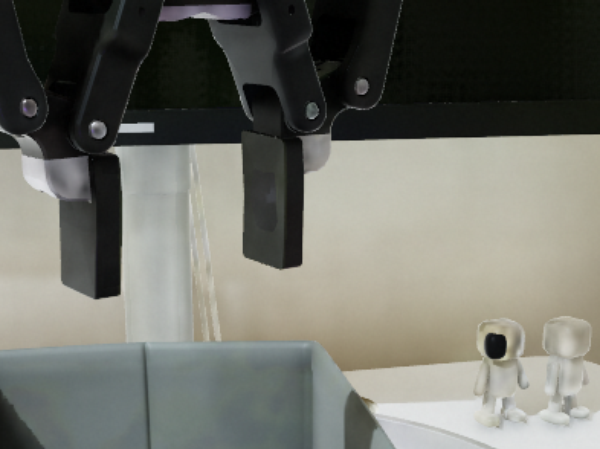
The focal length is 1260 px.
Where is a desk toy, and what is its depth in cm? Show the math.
Pixel: (570, 352)
Edge pixels: (563, 424), (566, 316)
Span in pixels = √((566 - 563)² + (424 - 316)²) = 108 px
Actual span ≈ 6.8 cm
Distance = focal length × actual span / span in pixels = 1260 × 6.8 / 108 = 79.3 cm
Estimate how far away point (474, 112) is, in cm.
65.7
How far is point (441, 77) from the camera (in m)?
0.653
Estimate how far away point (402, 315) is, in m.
0.940
